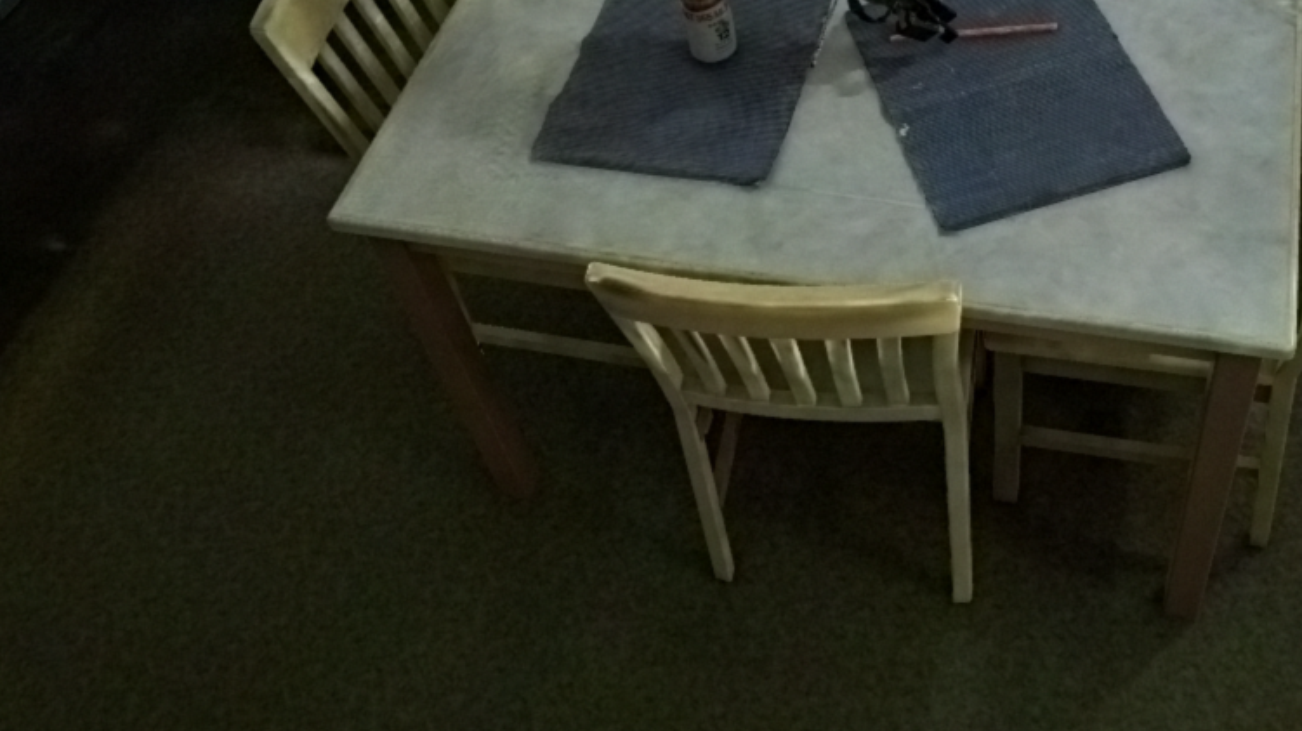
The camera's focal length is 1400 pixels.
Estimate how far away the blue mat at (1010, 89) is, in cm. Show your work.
Real span ≈ 32.9 cm
Edge pixels: (894, 124), (1128, 55)
Apparent span = √((1128 - 894)² + (124 - 55)²) = 244 px
Distance = focal length × real span / apparent span = 1400 × 32.9 / 244 = 188.8 cm
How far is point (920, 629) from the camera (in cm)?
214.6
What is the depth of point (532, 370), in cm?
253.8
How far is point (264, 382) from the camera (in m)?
2.577
